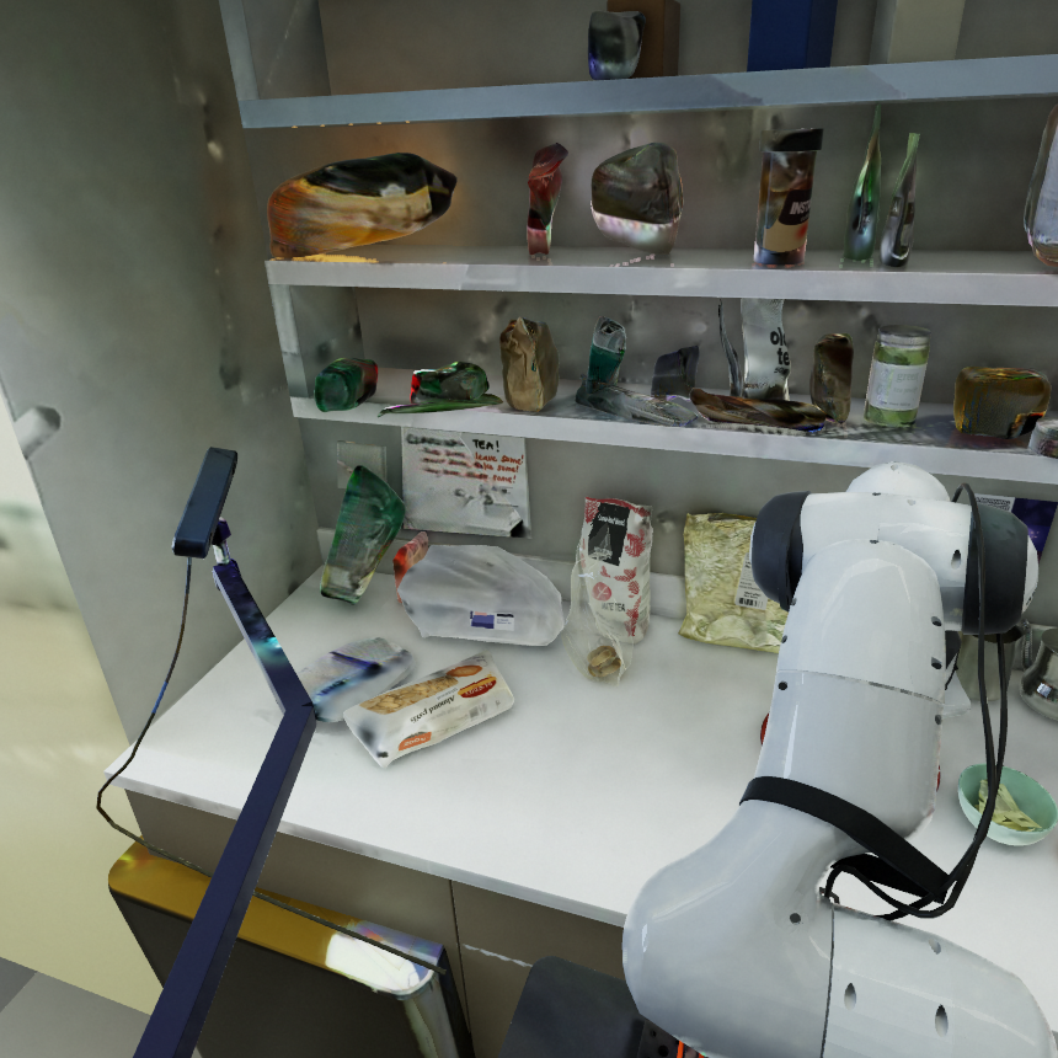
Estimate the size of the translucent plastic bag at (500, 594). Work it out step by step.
Actual size ~ 32.3 cm
Edges: (398, 586), (560, 599)
Apparent size = sqrt((560 - 398)**2 + (599 - 586)**2) = 163 px
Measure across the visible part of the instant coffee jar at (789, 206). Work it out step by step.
Actual size ~ 7.0 cm
Edges: (758, 204), (810, 208)
Apparent size = sqrt((810 - 758)**2 + (208 - 204)**2) = 52 px
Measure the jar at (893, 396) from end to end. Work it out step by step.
Actual size ~ 12.0 cm
Edges: (888, 427), (902, 348)
Apparent size = sqrt((902 - 888)**2 + (427 - 348)**2) = 80 px
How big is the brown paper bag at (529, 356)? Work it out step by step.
Actual size ~ 15.1 cm
Edges: (526, 318), (534, 411)
Apparent size = sqrt((534 - 526)**2 + (411 - 318)**2) = 93 px
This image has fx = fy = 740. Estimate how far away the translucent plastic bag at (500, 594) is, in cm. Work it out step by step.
Distance from the camera = focal length * actual size / apparent size = 740 * 32.3 / 163 = 146.6 cm
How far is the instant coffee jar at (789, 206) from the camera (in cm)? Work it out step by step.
Distance from the camera = focal length * actual size / apparent size = 740 * 7.0 / 52 = 99.6 cm
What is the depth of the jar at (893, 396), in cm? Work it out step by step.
Distance from the camera = focal length * actual size / apparent size = 740 * 12.0 / 80 = 111.0 cm
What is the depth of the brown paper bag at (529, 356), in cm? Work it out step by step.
Distance from the camera = focal length * actual size / apparent size = 740 * 15.1 / 93 = 120.2 cm
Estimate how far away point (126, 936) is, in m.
1.567
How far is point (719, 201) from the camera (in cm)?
117.2
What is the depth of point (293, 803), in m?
1.121
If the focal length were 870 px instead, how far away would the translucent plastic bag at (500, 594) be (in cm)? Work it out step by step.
Distance from the camera = focal length * actual size / apparent size = 870 * 32.3 / 163 = 172.4 cm
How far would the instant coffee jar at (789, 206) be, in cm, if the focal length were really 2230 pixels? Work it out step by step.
Distance from the camera = focal length * actual size / apparent size = 2230 * 7.0 / 52 = 300.2 cm
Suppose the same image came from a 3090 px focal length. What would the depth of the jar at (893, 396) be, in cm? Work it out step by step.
Distance from the camera = focal length * actual size / apparent size = 3090 * 12.0 / 80 = 463.5 cm
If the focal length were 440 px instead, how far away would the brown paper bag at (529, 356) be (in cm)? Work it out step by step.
Distance from the camera = focal length * actual size / apparent size = 440 * 15.1 / 93 = 71.4 cm
